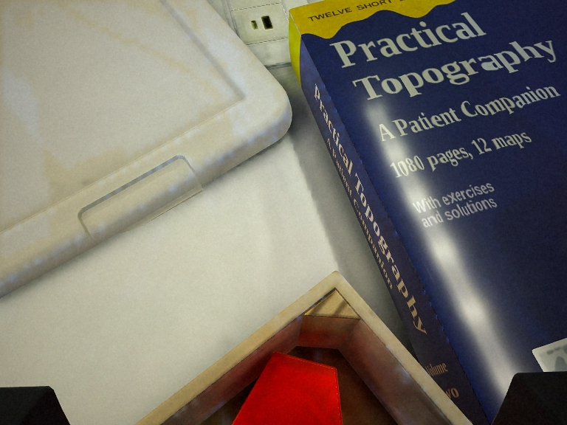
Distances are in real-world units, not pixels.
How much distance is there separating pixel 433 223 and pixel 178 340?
124 millimetres

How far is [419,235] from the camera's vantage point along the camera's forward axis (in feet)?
0.525

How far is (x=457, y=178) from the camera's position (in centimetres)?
17.2

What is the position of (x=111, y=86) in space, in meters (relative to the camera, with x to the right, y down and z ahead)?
(-0.102, -0.075, 0.239)

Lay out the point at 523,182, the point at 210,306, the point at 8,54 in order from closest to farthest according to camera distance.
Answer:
the point at 523,182
the point at 210,306
the point at 8,54

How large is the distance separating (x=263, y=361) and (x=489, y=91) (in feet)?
0.538

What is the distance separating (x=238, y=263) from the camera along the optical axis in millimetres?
202

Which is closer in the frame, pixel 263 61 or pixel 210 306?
pixel 210 306

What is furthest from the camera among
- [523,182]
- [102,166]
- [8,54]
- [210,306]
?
[8,54]

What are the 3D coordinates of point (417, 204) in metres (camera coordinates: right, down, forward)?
(0.056, -0.004, 0.167)

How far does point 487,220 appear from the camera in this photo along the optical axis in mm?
162

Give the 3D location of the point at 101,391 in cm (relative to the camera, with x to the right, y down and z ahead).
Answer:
(-7.9, 7.8, 17.4)

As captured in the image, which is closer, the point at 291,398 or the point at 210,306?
the point at 291,398

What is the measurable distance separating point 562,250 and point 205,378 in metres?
0.140

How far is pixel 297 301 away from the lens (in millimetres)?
129

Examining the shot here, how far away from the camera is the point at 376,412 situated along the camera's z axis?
16.7 centimetres

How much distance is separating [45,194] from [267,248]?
4.74 inches

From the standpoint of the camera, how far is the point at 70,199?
20.5 centimetres

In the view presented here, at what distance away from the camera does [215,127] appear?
22.3cm

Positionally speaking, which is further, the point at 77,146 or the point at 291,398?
the point at 77,146

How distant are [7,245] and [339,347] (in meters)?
0.166

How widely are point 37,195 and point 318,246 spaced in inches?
5.89

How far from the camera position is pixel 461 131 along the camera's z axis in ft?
0.603
